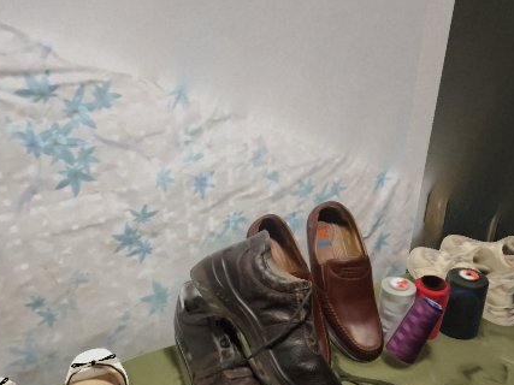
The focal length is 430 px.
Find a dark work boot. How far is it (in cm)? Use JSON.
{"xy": [234, 279], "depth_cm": 58.3}
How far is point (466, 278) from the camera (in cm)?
69.1
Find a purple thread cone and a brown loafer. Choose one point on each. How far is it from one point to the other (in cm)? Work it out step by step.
Purple thread cone: pixel (413, 338), depth ≈ 65.5 cm
Brown loafer: pixel (329, 234), depth ≈ 81.4 cm
Offset across the image ≈ 17.8 cm
Depth offset = 81.4 − 65.5 = 15.9 cm
Straight-line distance = √(offset across the image² + depth offset²) = √(17.8² + 15.9²) = 23.9 cm
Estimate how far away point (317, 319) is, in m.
0.682
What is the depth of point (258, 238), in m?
0.599
